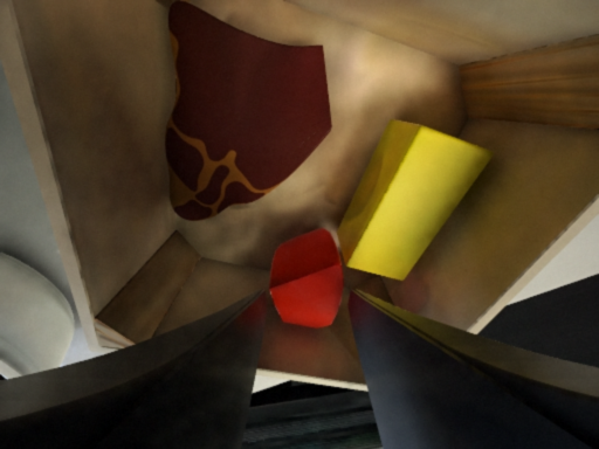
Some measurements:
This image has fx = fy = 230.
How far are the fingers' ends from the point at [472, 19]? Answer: 10.3 centimeters.
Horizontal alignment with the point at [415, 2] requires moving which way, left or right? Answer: Right.
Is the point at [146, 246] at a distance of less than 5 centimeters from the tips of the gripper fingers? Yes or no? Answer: No.
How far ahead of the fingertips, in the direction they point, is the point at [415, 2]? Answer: 1.5 centimeters.
